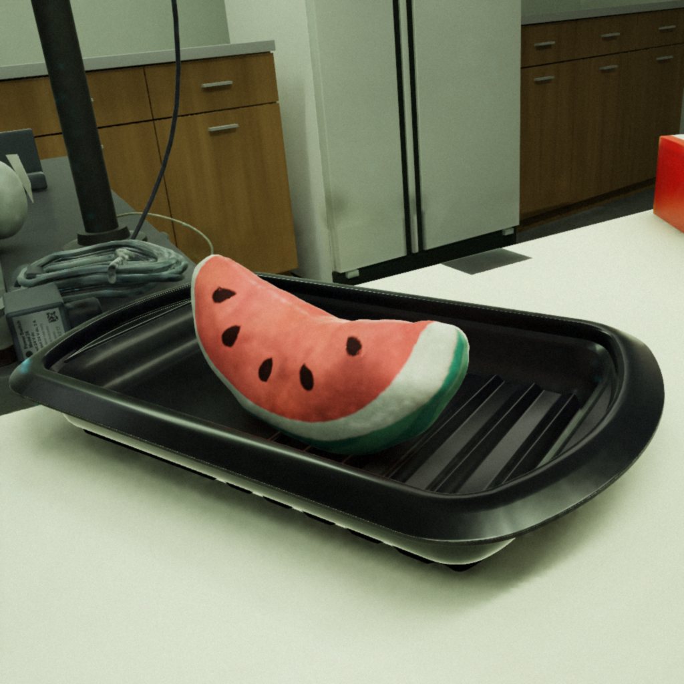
As seen in the photo, which lies farther from the camera: the spot at pixel (423, 606) or the spot at pixel (23, 319)?
The spot at pixel (23, 319).
In this image, is the plush watermelon slice at (302, 382) over 0.1 meters away from the camera? Reply YES or NO.
YES.
farther from camera: the spot at pixel (579, 254) or the spot at pixel (298, 371)?
The spot at pixel (579, 254).
So how far away from us is the spot at pixel (614, 566) in this picture?
Roughly 0.205 meters.
